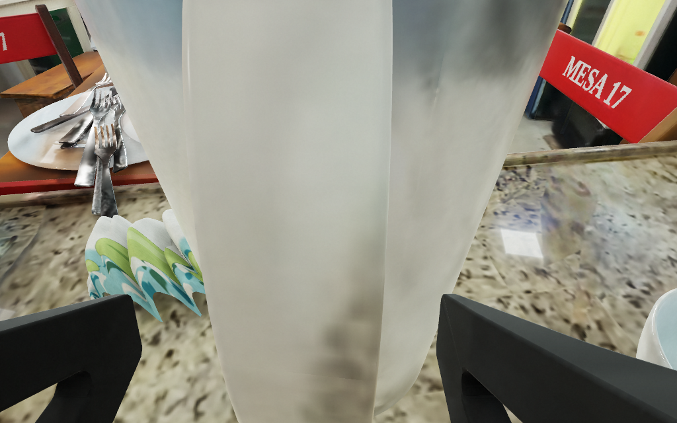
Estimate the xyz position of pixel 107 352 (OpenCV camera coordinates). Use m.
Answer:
(-0.040, 0.025, 0.064)

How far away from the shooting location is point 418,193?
0.339ft

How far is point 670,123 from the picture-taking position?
0.501 meters

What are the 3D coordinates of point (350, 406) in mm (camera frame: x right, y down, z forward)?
(2, 32, 60)

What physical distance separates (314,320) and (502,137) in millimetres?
87

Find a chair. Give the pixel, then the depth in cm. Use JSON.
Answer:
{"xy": [22, 34], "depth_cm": 87.9}

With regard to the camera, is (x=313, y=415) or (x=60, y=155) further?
(x=60, y=155)

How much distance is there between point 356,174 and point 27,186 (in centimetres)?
49.9

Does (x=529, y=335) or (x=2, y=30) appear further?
(x=2, y=30)

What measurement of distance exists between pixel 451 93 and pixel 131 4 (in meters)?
0.071

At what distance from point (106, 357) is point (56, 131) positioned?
0.525m

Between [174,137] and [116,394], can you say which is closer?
[116,394]

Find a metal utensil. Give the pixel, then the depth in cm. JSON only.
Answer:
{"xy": [110, 206], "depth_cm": 36.7}

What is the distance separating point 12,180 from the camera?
1.350 feet

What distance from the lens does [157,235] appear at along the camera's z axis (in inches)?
12.03

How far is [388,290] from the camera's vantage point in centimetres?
13.2

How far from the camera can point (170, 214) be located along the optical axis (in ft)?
1.025

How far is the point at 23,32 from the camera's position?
87.9 centimetres

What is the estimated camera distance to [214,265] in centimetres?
4.9
